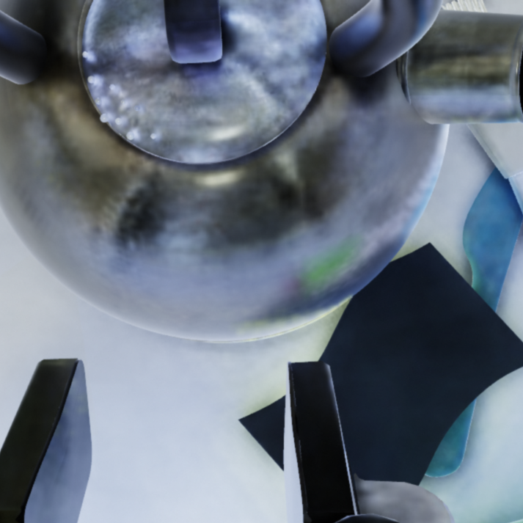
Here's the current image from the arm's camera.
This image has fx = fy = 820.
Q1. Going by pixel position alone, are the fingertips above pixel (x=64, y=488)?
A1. Yes.

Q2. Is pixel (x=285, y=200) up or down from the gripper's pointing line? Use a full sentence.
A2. In the gripper's frame, the vertical direction toward pixel (x=285, y=200) is down.

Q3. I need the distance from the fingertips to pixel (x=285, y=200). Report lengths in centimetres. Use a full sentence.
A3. Measured at the fingertips, my distance to pixel (x=285, y=200) is 13.3 cm.

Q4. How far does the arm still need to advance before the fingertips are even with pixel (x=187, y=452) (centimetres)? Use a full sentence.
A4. For the fingertips to be even with pixel (x=187, y=452), the arm must advance 19.2 cm.

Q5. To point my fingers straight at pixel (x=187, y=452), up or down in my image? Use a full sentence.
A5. Judging by the wrist camera, the tool tip reaches alignment with pixel (x=187, y=452) by moving down.

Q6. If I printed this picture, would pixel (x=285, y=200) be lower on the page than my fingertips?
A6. No.

